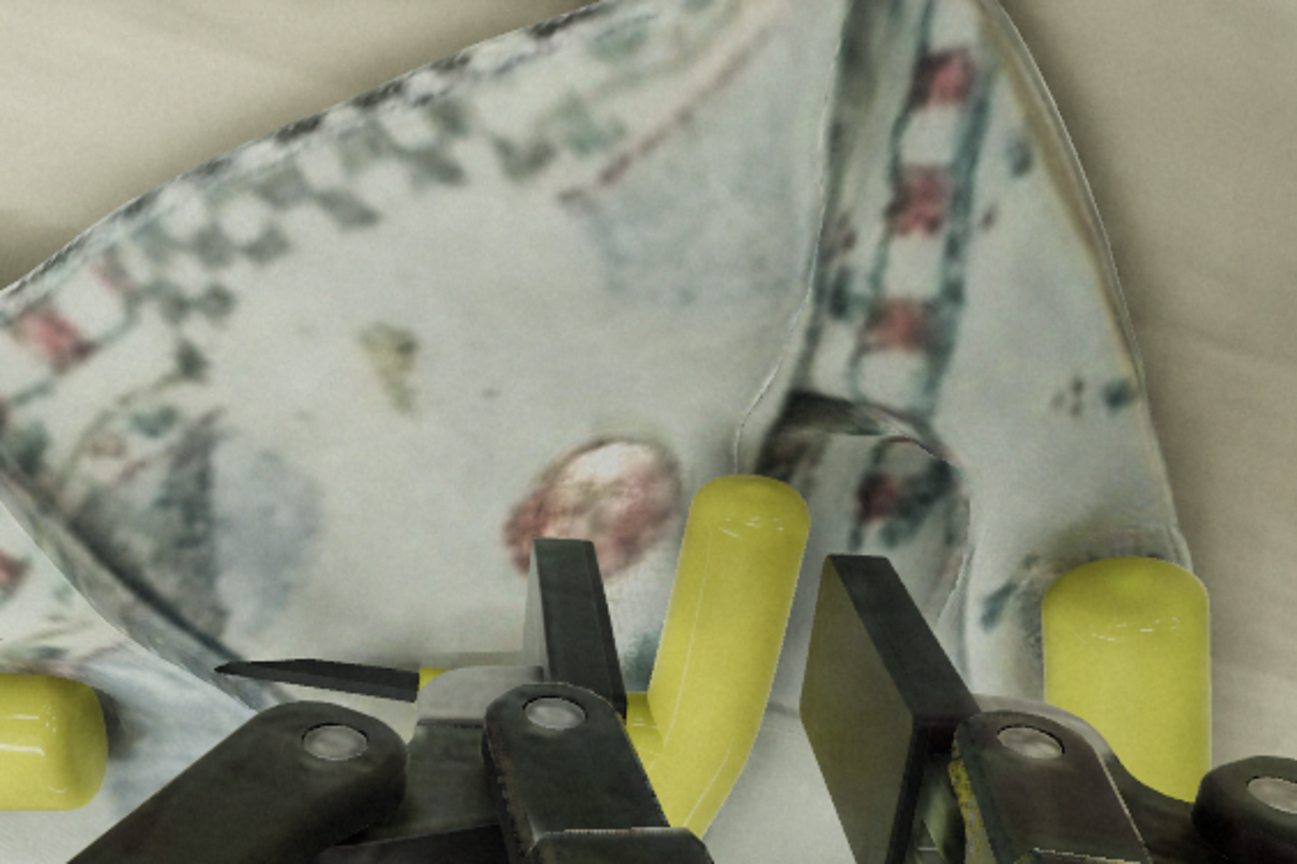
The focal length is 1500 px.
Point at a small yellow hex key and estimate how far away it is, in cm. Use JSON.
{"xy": [701, 761], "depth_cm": 19.8}
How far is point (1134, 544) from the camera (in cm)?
19.0
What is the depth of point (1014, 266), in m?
0.167
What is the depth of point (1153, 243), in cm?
17.8
